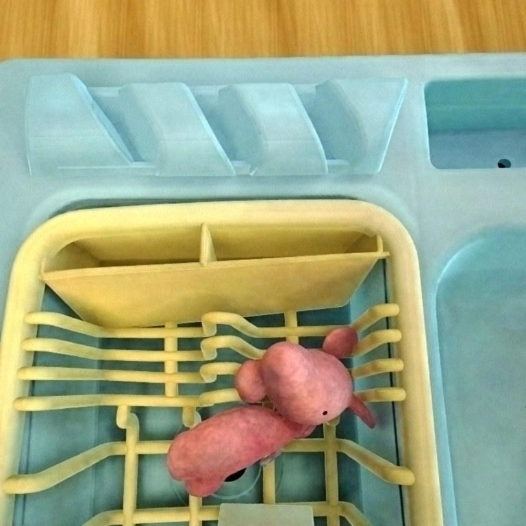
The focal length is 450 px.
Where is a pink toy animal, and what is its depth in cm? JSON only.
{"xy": [320, 386], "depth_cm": 14.2}
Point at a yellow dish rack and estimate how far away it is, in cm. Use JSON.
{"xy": [119, 259], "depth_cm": 18.3}
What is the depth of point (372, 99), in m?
0.139
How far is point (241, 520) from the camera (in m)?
0.159
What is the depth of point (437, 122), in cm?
19.2
